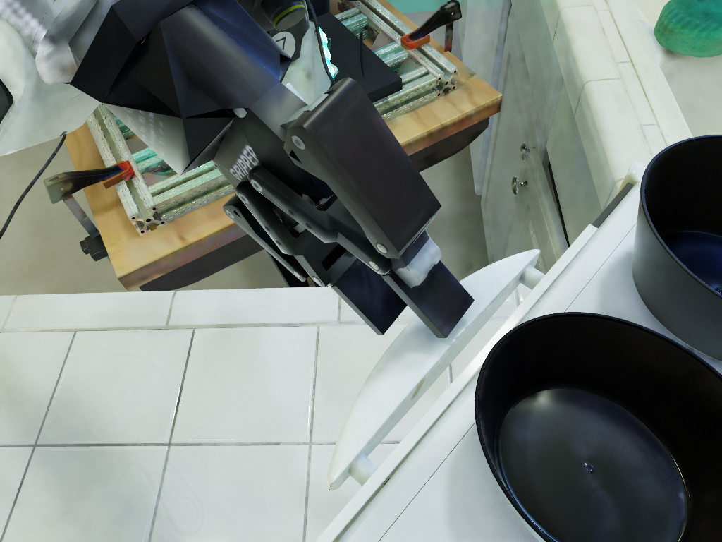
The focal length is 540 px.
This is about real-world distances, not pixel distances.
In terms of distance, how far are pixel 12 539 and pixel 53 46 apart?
0.37 m

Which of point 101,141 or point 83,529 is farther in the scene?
point 101,141

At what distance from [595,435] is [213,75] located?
7.59 inches

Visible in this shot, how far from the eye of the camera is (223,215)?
2.375 ft

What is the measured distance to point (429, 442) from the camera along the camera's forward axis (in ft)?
0.69

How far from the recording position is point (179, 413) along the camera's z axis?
0.44 m

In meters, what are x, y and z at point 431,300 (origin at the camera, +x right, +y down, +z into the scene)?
(0.029, 0.012, 0.222)

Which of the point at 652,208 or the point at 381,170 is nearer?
the point at 381,170

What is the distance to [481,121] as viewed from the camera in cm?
84.2

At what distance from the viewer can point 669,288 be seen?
20.5 cm

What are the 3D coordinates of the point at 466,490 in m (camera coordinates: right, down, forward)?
(0.039, 0.080, 0.198)

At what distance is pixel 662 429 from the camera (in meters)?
0.20

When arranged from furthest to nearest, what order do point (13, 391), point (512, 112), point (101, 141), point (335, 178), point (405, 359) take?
point (512, 112), point (101, 141), point (13, 391), point (405, 359), point (335, 178)

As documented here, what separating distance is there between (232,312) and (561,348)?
345 millimetres

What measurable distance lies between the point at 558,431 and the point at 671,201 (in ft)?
0.39

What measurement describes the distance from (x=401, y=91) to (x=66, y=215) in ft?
4.95

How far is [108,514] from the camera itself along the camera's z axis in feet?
1.31

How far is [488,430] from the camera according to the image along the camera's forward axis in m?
0.19

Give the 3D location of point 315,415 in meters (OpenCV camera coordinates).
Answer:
(-0.036, 0.114, 0.429)

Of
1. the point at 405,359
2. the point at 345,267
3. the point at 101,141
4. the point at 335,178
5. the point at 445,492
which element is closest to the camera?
the point at 335,178

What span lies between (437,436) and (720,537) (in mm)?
94

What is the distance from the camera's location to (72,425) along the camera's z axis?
0.44m
